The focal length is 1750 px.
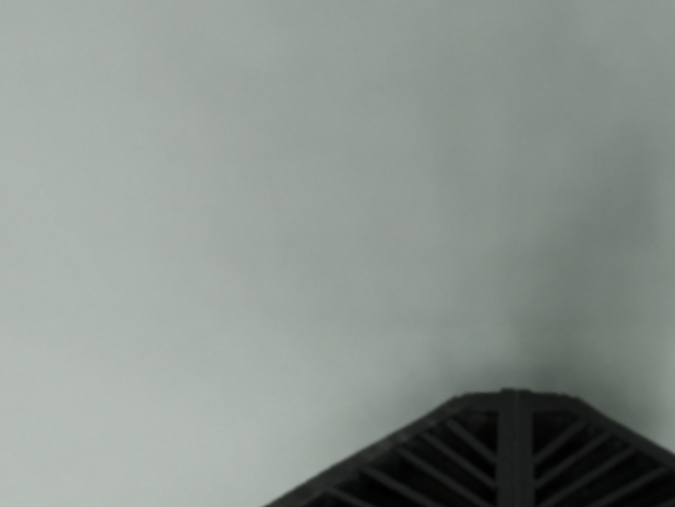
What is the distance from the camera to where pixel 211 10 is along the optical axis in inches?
4.90

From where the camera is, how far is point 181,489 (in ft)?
0.493

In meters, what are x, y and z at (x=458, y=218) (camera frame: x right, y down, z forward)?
(0.009, -0.003, 0.131)

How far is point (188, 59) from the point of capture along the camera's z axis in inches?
4.99

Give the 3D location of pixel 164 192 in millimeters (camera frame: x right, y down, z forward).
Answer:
(-13, -5, 133)

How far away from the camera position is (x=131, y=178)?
13.3cm

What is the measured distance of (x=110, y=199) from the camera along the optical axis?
13.4 centimetres

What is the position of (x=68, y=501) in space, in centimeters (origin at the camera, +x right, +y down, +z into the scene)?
(-2.3, 2.1, 15.2)

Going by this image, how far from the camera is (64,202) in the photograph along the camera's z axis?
13.4cm

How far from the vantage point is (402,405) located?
142 millimetres

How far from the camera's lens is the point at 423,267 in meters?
0.134

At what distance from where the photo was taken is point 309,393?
5.61 inches
